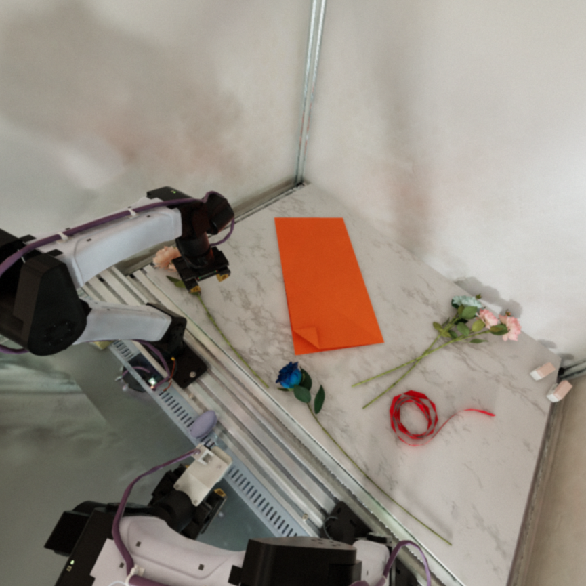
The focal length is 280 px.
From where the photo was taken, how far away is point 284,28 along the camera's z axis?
2.433 feet

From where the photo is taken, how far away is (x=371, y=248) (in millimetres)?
989

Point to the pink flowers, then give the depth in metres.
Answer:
(503,328), 0.754 metres

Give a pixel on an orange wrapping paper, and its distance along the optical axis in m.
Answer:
(341, 309), 0.832 m

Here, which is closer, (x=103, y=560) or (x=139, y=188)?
(x=103, y=560)

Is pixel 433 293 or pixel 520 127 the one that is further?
pixel 433 293

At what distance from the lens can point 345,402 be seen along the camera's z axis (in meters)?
0.696

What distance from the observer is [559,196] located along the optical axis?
0.570 meters

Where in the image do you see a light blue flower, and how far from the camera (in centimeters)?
(469, 309), 79.7 centimeters

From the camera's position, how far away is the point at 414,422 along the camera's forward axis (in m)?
0.673

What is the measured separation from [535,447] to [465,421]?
19.6 cm

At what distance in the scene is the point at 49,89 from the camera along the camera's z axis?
0.553 m

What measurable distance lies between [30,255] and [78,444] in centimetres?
43.8

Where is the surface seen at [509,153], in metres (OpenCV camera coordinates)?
(0.545, -0.346, 0.600)

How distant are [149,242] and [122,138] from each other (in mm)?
355

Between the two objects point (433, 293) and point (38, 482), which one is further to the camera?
point (433, 293)

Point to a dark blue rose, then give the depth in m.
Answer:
(303, 379), 0.661 m

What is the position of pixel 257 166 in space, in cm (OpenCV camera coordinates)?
(-9.6, -44.4, 100.6)

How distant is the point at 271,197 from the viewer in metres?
1.159

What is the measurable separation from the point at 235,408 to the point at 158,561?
39.3cm

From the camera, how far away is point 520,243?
691 millimetres
